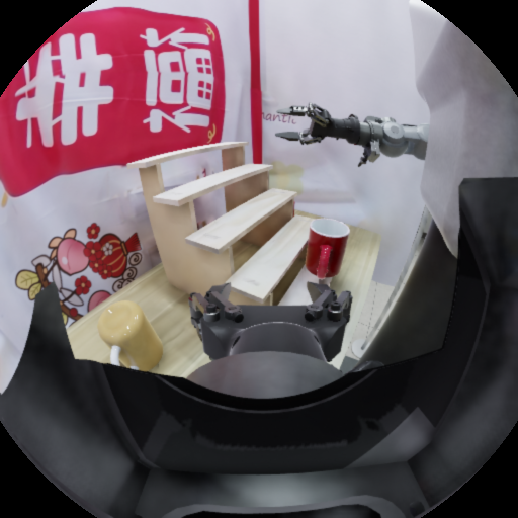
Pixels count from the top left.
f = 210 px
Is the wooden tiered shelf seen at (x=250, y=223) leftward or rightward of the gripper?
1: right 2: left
2
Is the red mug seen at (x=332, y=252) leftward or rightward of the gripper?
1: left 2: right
2
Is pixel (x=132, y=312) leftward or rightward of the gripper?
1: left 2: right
1
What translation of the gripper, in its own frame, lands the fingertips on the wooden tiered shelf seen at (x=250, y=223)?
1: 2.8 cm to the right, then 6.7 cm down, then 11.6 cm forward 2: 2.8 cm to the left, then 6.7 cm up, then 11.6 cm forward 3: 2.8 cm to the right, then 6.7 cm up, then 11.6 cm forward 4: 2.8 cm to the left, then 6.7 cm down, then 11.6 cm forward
2
